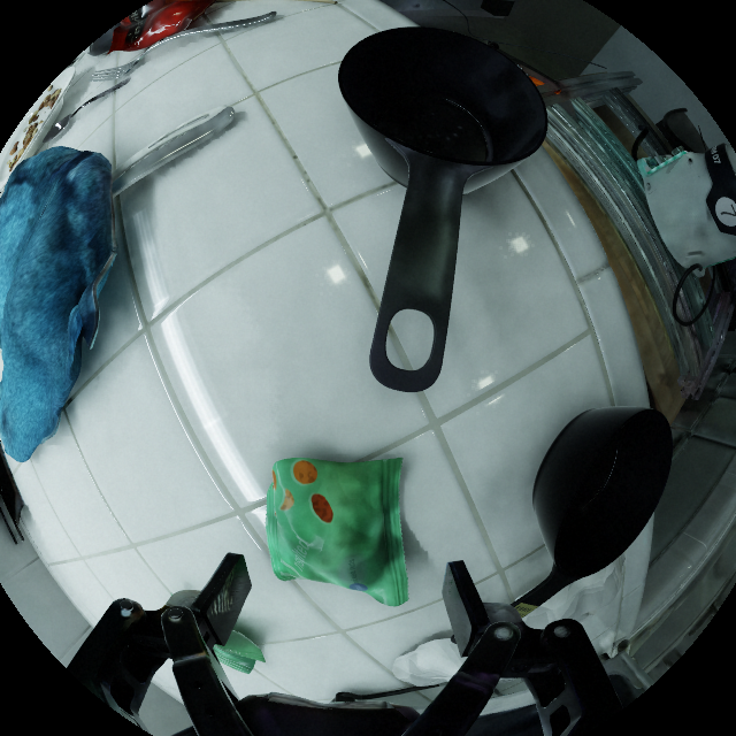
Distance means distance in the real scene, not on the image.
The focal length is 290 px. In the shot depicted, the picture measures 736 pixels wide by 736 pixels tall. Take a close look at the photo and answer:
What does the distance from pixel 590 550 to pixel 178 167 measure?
32.3cm

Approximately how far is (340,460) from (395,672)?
0.190 meters

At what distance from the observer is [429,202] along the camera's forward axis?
0.262 feet

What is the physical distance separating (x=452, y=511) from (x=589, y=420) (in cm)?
8.2

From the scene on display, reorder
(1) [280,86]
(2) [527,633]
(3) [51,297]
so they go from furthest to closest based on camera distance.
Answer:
(1) [280,86], (3) [51,297], (2) [527,633]

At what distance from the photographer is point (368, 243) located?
12.5 centimetres

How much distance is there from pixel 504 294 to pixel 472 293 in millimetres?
17

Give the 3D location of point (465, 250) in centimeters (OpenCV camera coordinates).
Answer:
(4.6, -5.5, 12.5)

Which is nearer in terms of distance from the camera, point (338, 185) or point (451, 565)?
point (451, 565)

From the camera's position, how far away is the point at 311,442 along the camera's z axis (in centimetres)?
13.0

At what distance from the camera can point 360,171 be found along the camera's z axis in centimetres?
12.2

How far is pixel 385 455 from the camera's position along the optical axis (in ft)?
0.429

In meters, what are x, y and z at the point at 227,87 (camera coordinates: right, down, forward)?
(-0.094, -0.187, 0.115)

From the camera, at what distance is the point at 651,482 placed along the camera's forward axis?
101mm

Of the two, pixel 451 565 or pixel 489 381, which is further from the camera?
pixel 489 381

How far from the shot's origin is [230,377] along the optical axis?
0.128 meters

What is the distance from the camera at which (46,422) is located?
119 millimetres
